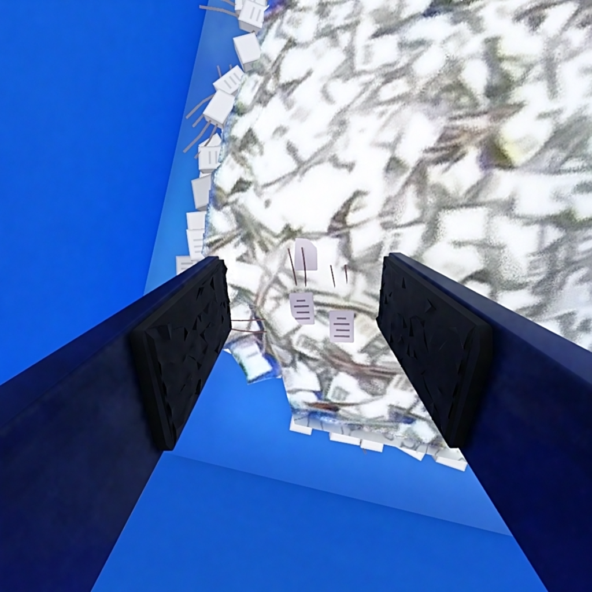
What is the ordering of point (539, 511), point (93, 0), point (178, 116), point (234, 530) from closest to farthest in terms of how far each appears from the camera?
point (539, 511), point (93, 0), point (234, 530), point (178, 116)

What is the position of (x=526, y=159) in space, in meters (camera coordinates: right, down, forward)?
(0.092, -0.054, 0.109)

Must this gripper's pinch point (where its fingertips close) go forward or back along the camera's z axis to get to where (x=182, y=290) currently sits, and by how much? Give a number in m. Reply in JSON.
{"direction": "back", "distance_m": 0.033}

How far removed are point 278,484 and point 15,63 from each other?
0.180 metres

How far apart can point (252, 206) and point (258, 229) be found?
0.010 meters

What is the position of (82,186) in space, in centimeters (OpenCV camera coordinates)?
(-7.4, -3.8, 9.5)

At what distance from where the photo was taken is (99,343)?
38 mm

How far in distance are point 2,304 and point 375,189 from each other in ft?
0.432

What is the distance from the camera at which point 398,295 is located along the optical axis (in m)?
0.074

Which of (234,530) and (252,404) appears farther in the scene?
(252,404)

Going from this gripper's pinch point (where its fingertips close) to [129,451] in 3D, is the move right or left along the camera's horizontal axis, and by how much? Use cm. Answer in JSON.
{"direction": "left", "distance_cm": 2.8}

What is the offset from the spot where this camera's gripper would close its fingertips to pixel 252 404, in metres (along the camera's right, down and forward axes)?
(-0.025, 0.057, 0.047)

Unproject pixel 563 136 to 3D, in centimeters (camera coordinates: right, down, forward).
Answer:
(10.7, -6.4, 11.0)

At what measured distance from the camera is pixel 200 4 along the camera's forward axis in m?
0.131

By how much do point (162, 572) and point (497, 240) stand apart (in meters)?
0.169

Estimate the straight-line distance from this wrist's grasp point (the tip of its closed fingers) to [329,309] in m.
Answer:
0.030

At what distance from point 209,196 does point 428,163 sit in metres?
0.096

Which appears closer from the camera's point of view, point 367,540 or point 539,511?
point 539,511

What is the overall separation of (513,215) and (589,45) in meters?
0.085

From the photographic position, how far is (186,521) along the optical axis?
0.110 metres

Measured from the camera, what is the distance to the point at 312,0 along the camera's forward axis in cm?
12.9

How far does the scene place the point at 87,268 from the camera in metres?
0.104

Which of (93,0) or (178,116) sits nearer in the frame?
(93,0)

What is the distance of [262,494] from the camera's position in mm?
131

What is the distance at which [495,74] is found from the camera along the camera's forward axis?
116mm

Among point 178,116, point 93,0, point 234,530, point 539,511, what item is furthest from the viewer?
point 178,116

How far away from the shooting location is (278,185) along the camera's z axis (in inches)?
4.70
